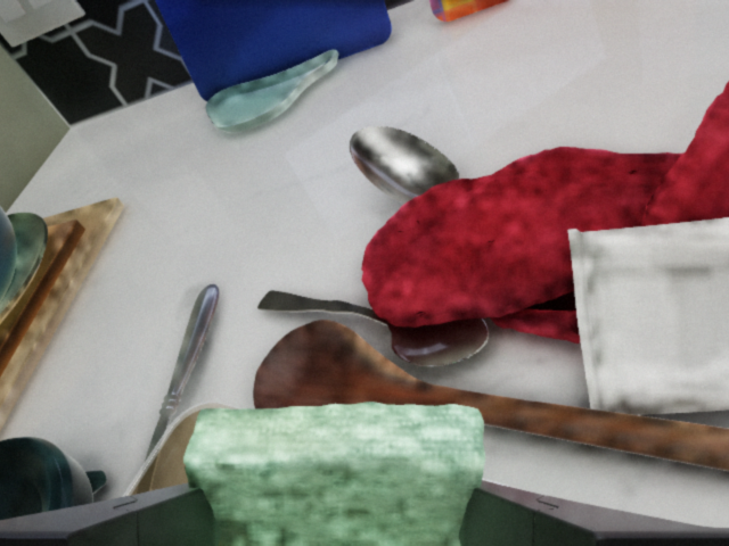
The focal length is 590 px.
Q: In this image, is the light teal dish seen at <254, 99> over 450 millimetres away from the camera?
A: Yes.
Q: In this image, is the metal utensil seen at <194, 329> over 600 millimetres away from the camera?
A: No.
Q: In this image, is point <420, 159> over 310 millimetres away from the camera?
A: Yes.
